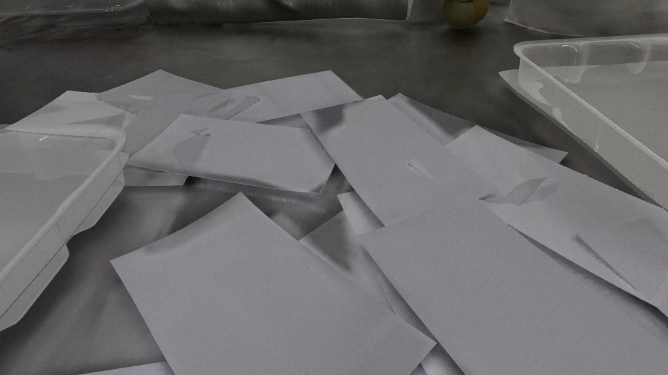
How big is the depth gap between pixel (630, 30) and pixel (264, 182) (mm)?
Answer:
148 mm
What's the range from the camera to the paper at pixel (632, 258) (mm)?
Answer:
148 mm
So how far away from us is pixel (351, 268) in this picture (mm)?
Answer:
153 mm
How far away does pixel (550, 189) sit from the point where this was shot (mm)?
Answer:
185 mm
